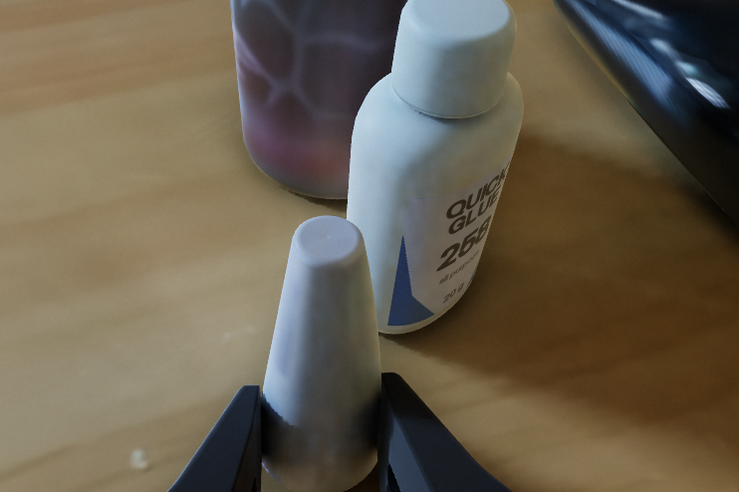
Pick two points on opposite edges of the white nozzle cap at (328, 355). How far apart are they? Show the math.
Physical size ≈ 1.6 cm
Edges: (270, 352), (380, 359)
Size in the image = √((380 - 270)² + (359 - 352)²) = 110 px
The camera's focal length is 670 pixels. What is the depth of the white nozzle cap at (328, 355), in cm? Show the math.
Depth = focal length × physical size / size in the image = 670 × 1.6 / 110 = 9.7 cm
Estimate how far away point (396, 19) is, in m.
0.129
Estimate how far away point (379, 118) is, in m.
0.106
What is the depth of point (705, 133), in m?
0.157
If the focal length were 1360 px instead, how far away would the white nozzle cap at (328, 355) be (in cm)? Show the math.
Depth = focal length × physical size / size in the image = 1360 × 1.6 / 110 = 19.8 cm
